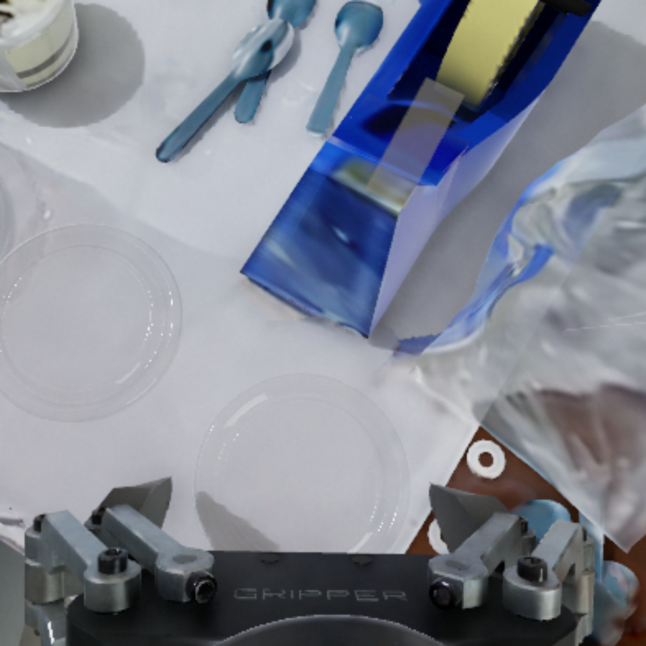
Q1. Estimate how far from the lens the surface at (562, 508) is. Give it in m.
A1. It's about 0.239 m away.

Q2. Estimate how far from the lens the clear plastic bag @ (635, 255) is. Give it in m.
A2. It's about 0.199 m away.

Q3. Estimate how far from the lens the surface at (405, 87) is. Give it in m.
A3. It's about 0.237 m away.

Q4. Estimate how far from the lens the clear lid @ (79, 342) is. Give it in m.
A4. It's about 0.240 m away.

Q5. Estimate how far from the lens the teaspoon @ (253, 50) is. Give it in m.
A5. It's about 0.272 m away.

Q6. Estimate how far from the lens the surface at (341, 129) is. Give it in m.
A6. It's about 0.210 m away.

